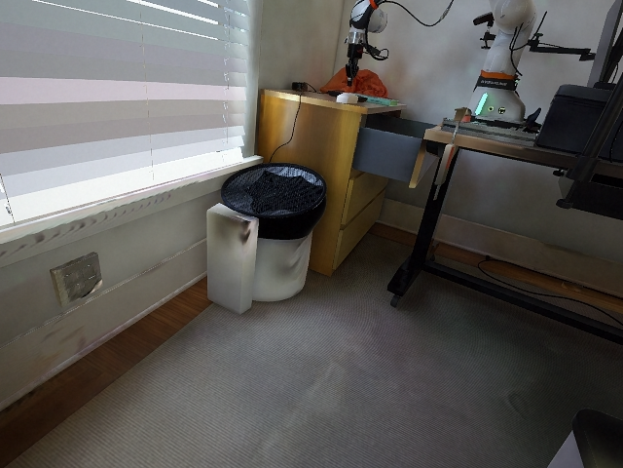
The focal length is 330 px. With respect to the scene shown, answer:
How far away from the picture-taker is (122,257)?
1015 mm

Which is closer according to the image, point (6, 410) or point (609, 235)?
point (6, 410)

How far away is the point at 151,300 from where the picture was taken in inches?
46.17

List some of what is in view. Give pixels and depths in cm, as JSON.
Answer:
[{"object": "hamper", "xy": [292, 258], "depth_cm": 125.3}, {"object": "white container", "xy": [236, 264], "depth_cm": 114.1}]

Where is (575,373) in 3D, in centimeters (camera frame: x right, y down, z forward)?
(96.9, 51.2, 119.4)

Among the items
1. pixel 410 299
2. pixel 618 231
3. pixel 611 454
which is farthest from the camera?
pixel 618 231

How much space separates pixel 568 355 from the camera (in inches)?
50.42

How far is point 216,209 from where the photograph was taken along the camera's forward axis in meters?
1.133

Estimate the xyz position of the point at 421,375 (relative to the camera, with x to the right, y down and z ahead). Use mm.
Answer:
(369, 472, 1087)

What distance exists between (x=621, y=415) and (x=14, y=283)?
1.785 meters

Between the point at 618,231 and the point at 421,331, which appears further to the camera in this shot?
the point at 618,231

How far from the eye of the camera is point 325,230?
1.471 m

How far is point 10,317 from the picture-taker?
775mm

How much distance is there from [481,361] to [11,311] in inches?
55.94

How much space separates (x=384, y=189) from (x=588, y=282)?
1248 millimetres

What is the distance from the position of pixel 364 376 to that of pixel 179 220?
84.2 cm

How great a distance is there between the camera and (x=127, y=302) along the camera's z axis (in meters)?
1.071

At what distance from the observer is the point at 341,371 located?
105.5 cm
